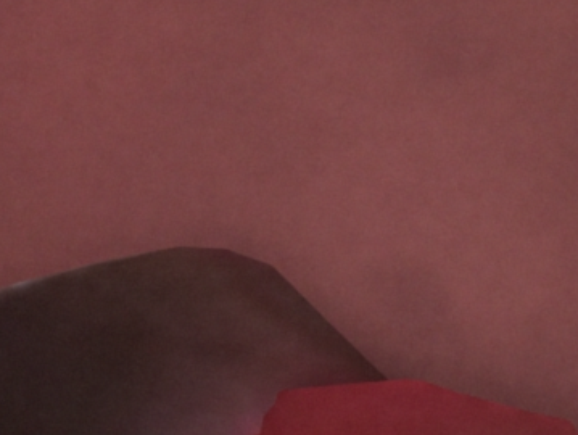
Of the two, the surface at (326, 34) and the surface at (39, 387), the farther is the surface at (326, 34).
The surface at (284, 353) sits 52.2cm from the camera.
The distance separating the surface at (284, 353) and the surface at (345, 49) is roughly 9.3cm.
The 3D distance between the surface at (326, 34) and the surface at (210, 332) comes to 10.0cm.
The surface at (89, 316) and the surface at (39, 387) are 1.4cm apart.
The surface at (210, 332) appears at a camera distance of 51.7cm.
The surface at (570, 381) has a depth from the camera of 56.0cm.
